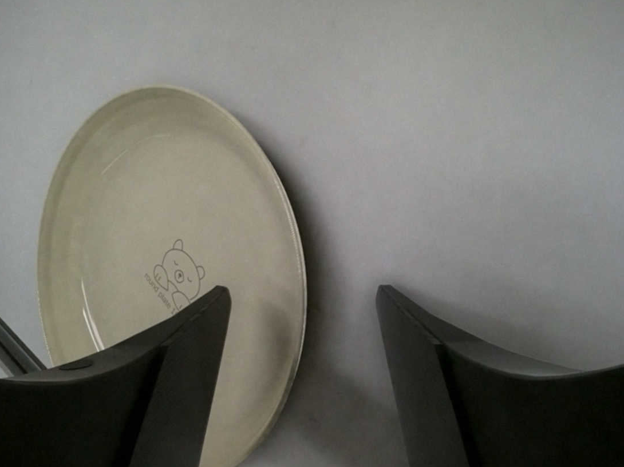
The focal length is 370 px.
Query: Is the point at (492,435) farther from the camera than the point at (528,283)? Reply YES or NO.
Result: NO
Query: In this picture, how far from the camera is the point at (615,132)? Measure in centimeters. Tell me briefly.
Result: The point at (615,132) appears at a camera distance of 11.9 centimetres.
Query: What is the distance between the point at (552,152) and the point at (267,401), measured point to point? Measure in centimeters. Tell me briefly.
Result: Between the point at (552,152) and the point at (267,401), the distance is 15.3 centimetres.
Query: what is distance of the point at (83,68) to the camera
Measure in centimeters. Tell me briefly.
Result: The camera is separated from the point at (83,68) by 26.1 centimetres.
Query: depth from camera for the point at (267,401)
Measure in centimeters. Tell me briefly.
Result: The point at (267,401) lies at roughly 16.8 centimetres from the camera.
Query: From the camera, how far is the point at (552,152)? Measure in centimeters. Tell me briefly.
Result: The z-distance from the camera to the point at (552,152) is 12.7 centimetres.
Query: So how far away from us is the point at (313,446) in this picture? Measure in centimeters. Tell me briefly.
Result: The distance from the camera to the point at (313,446) is 17.1 centimetres.
